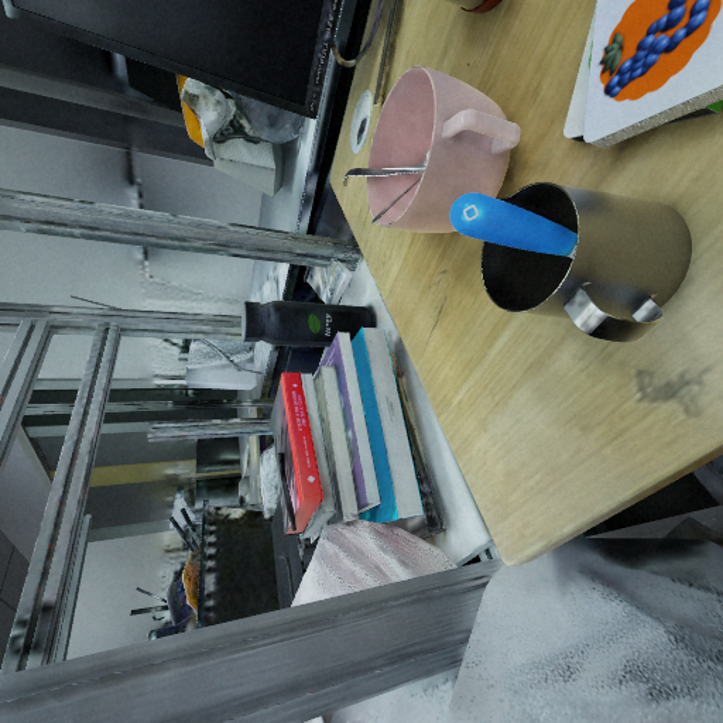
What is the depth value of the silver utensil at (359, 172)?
39.1 cm
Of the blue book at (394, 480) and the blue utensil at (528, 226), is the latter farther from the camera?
No
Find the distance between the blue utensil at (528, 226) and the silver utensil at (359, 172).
23.1 cm
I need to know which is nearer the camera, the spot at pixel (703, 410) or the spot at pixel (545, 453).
The spot at pixel (703, 410)
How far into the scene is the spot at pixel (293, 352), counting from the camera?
174.3 cm
